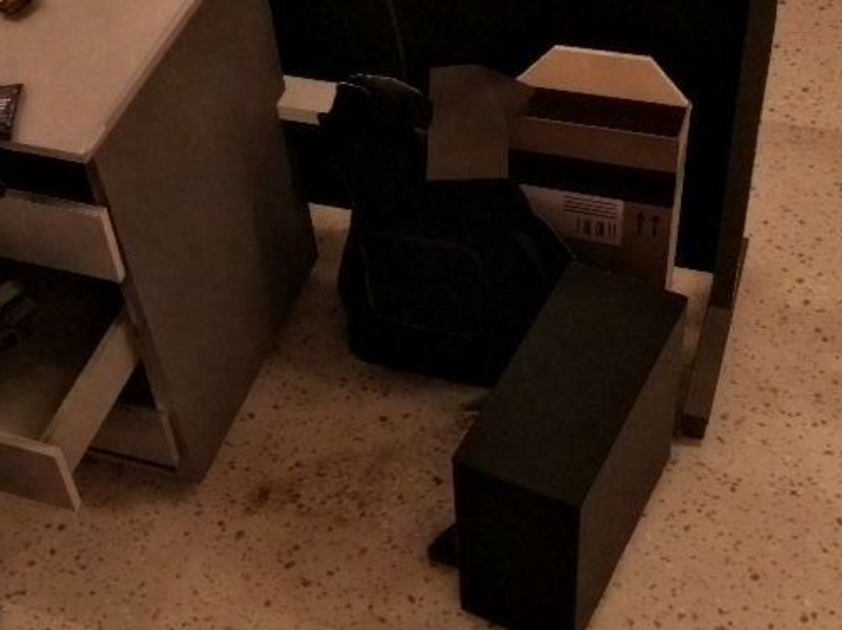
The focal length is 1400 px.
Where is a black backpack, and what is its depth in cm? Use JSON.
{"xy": [534, 294], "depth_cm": 244.0}
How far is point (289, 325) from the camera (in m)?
2.85
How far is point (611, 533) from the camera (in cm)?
222.9
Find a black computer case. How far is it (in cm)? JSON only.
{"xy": [586, 361], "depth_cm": 214.8}
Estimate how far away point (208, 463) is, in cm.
253.8
